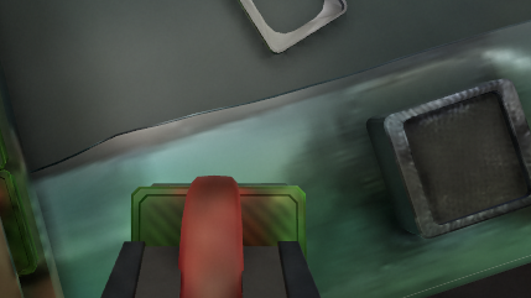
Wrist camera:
**Question:** How far should I advance the hand so its fingertips are level with the grey square block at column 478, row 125?
**Answer:** Approximately 0.17 metres

**Question:** Give the lateral move that would center the gripper on the grey square block.
**Answer:** Right: 0.11 metres

